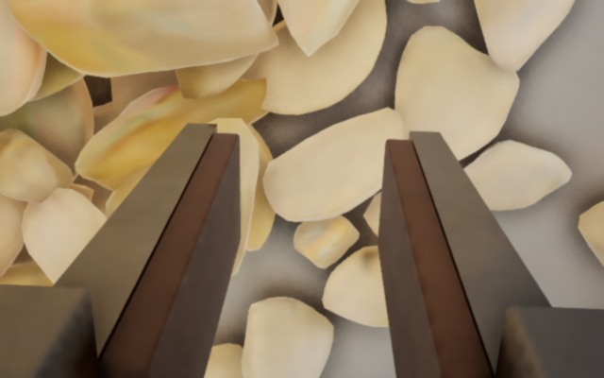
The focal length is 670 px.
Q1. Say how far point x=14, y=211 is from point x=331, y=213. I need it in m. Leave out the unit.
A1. 0.067

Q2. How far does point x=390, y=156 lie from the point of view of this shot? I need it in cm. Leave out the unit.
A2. 7.7

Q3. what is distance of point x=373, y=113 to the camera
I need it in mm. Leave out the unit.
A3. 151

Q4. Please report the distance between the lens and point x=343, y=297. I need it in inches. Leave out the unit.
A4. 6.8

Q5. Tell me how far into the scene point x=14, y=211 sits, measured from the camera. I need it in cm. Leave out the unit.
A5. 13.3

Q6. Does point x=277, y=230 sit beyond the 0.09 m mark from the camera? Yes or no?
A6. Yes

